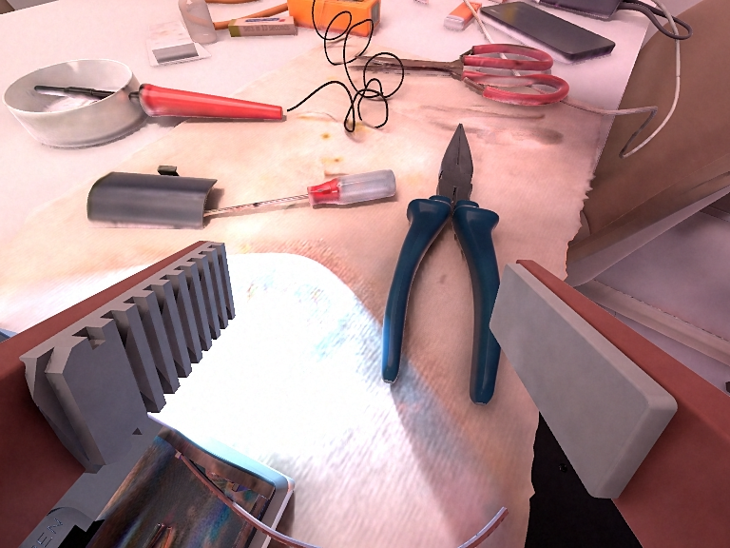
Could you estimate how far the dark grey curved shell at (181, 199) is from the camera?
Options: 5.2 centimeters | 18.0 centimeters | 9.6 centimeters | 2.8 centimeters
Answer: 18.0 centimeters
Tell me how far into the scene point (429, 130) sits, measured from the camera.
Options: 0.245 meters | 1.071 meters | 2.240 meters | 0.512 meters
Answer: 0.245 meters
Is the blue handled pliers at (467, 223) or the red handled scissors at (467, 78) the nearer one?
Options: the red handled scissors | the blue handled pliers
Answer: the blue handled pliers
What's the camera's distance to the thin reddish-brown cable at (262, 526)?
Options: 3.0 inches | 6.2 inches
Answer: 3.0 inches
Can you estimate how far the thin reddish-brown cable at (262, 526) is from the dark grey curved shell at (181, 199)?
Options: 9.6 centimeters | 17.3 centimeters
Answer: 17.3 centimeters
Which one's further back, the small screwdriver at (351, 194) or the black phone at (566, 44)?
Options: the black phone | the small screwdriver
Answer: the black phone
